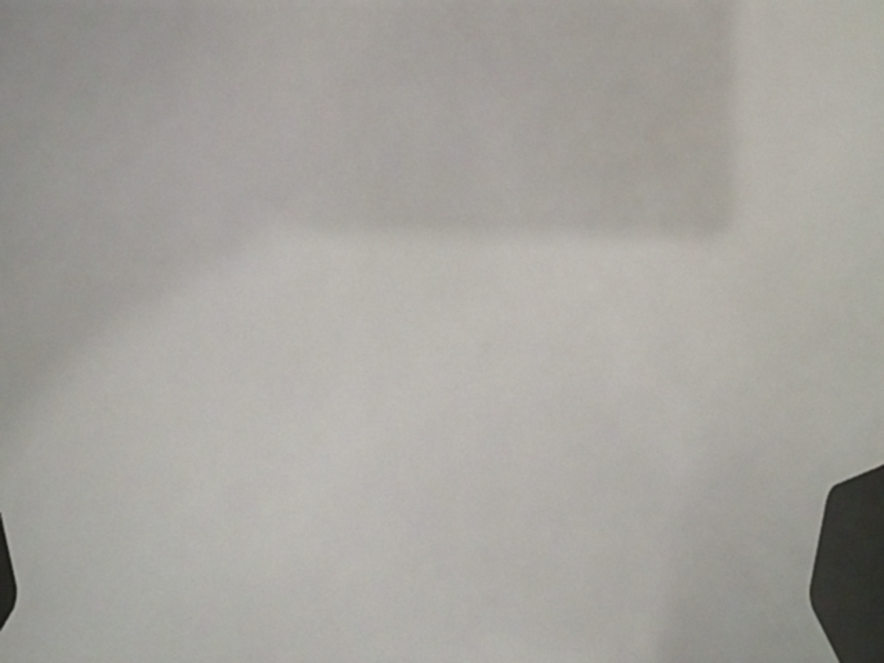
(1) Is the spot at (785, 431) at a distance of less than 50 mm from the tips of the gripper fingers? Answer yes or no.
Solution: no
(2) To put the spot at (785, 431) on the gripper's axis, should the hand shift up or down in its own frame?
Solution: down
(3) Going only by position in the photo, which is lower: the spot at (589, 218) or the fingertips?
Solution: the fingertips
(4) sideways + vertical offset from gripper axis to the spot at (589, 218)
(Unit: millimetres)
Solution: 32 mm right; 11 mm down
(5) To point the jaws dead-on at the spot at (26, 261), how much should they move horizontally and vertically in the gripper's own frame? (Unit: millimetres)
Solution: 82 mm left; 21 mm down
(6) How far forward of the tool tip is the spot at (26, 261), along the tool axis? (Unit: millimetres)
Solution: approx. 122 mm
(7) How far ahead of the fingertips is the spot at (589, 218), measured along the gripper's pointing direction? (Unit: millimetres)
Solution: approx. 121 mm
